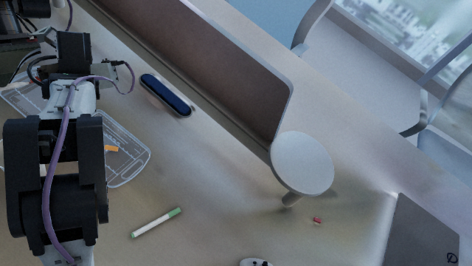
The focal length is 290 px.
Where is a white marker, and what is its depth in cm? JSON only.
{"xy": [147, 228], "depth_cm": 67.7}
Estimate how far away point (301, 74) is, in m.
1.200
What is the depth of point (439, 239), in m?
0.931
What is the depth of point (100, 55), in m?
0.926
